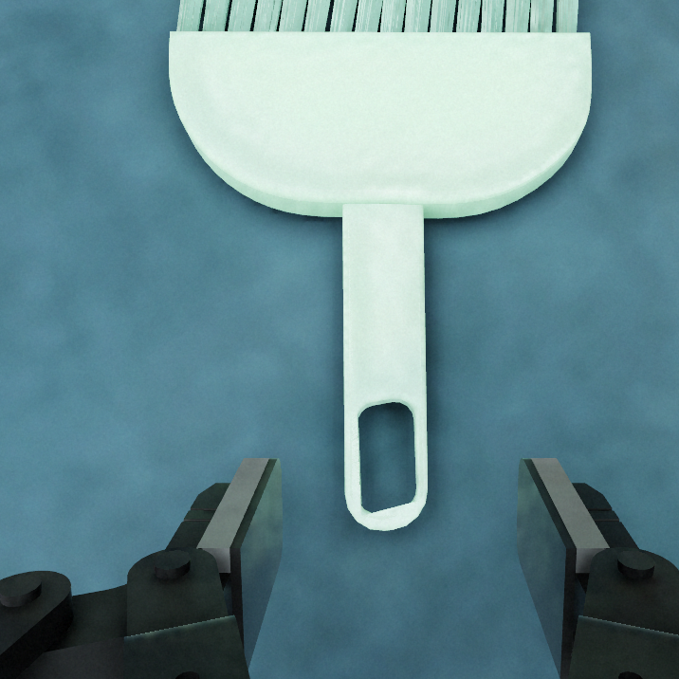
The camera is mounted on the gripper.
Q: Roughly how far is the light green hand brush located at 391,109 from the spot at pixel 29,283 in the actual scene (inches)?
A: about 4.2 inches
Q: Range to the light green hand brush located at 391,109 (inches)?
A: about 7.4 inches
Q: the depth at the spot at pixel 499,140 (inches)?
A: about 7.3 inches
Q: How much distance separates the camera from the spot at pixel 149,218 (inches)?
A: about 8.0 inches
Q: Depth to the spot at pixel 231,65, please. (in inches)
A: about 7.7 inches
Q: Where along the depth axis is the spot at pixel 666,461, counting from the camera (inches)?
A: about 7.2 inches
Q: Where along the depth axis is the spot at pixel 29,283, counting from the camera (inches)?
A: about 8.0 inches
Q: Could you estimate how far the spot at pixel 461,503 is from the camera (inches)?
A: about 7.3 inches
